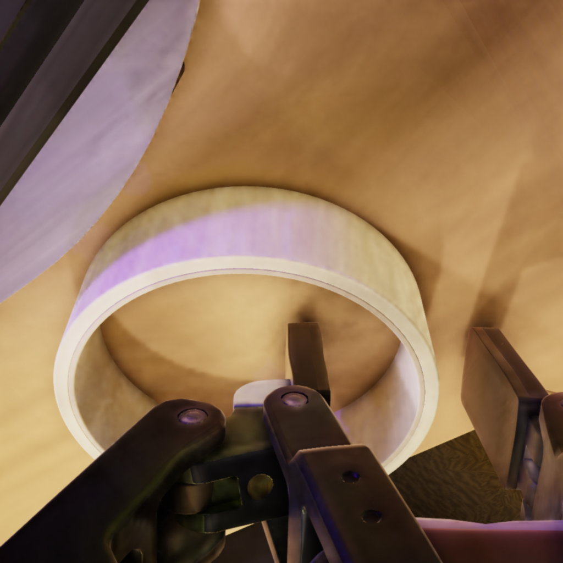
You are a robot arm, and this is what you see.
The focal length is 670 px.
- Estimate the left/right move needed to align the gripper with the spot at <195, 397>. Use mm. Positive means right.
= -51
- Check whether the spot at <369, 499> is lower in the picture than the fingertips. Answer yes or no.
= yes
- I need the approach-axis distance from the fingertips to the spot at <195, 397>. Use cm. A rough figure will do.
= 1
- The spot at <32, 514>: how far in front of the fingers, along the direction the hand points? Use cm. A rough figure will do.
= 3
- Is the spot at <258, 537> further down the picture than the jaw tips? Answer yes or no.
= yes
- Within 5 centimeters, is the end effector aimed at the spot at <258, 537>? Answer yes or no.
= no
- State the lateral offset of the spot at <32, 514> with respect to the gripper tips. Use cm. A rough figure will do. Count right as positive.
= -11
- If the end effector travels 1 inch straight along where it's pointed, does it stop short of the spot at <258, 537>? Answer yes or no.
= yes
